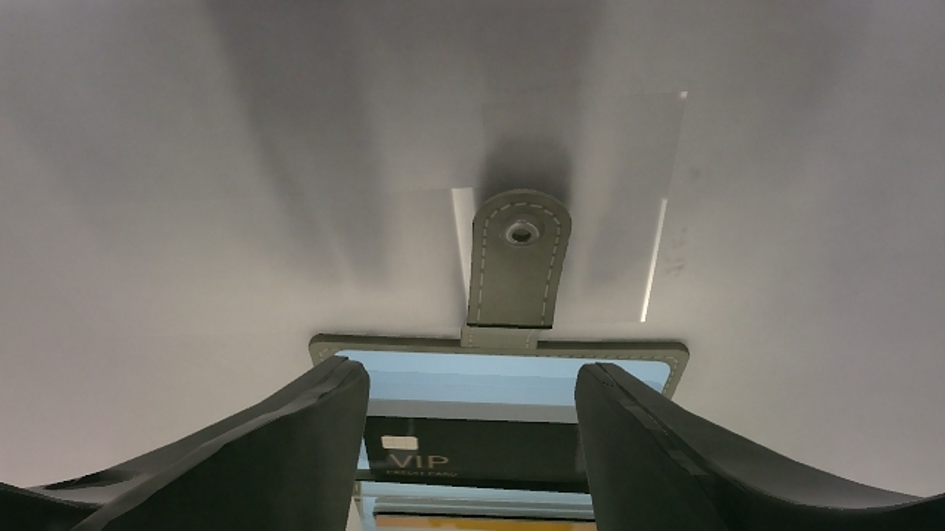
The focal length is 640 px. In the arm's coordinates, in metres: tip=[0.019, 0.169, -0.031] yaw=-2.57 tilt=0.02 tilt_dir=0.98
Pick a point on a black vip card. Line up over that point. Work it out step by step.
Black vip card: pixel (523, 462)
Spot straight below the gripper: (473, 305)
Offset right in the image ≈ 0.017 m
Offset up in the image ≈ -0.088 m
Image right, in the arm's axes = (cos(yaw), sin(yaw)) = (cos(-2.57), sin(-2.57)) = (-0.841, -0.541)
Image up, in the arm's axes = (-sin(yaw), cos(yaw)) = (0.541, -0.841)
Move = offset right × image right + offset up × image up = 0.017 × (-0.841, -0.541) + (-0.088) × (0.541, -0.841) = (-0.062, 0.065) m
New position = tip + move = (0.019, 0.169) + (-0.062, 0.065) = (-0.043, 0.234) m
Length of the move = √((-0.062)² + 0.065²) = 0.090 m
Lined up before the move (within 0.02 m)? 0.090 ≥ 0.02, so no
